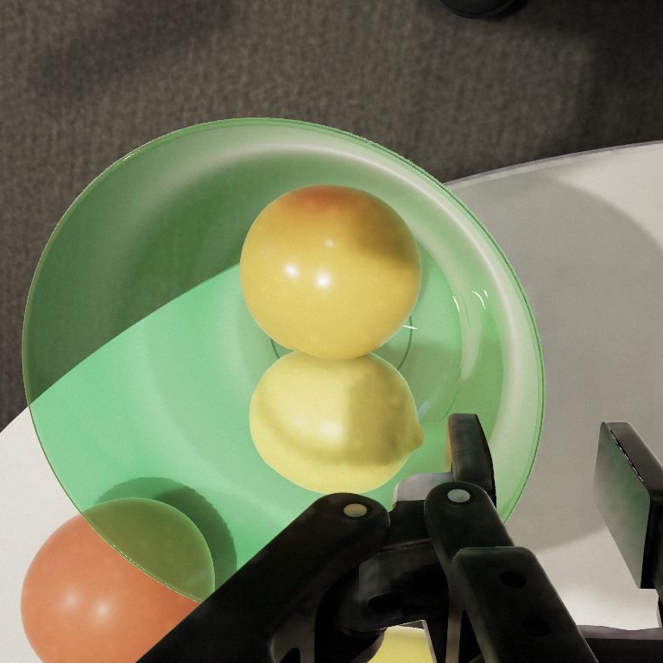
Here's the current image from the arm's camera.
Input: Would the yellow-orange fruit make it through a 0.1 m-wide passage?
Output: yes
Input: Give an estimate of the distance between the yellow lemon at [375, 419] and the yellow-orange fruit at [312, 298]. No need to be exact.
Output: about 0.05 m
